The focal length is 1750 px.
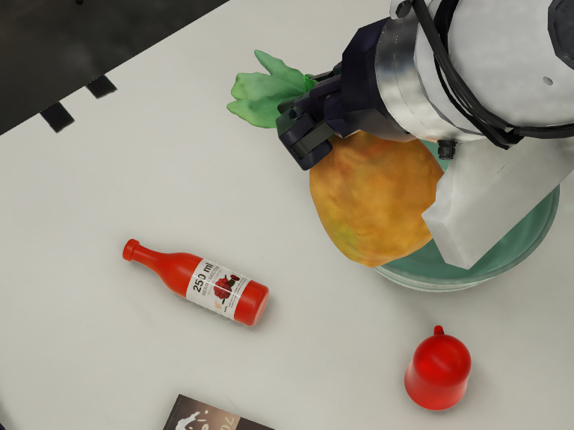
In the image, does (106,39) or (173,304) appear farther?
(106,39)

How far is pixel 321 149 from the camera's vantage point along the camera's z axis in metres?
1.05

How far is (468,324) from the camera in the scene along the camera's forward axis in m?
1.28

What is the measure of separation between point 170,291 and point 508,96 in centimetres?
46.6

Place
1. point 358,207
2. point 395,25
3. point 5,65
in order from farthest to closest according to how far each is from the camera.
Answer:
1. point 5,65
2. point 358,207
3. point 395,25

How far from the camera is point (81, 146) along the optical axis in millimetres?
1334

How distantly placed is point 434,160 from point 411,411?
20.3 cm

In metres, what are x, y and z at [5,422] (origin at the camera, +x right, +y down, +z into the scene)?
(-0.197, 0.145, 1.223)

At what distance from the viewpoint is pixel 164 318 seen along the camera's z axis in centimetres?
126.7

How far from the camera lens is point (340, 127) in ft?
3.41

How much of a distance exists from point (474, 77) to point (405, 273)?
1.084 feet

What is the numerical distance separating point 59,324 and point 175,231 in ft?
0.37

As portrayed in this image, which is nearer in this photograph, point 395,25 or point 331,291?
point 395,25

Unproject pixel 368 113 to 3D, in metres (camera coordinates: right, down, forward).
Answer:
(0.047, -0.058, 1.007)

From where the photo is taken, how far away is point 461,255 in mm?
992

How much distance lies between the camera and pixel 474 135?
947 mm

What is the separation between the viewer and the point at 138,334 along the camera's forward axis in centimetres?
126.0

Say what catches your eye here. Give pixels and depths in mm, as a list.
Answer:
- red bottle (184,275): 1251 mm
